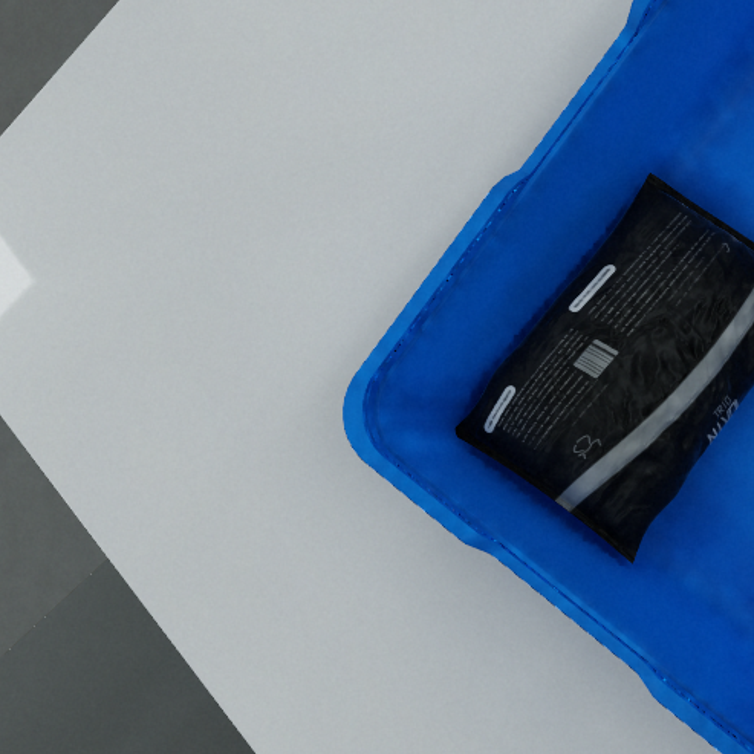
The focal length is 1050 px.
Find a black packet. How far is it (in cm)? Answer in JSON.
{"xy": [614, 369], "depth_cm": 41.1}
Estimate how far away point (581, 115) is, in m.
0.404
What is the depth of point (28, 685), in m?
1.413
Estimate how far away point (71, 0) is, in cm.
146.0
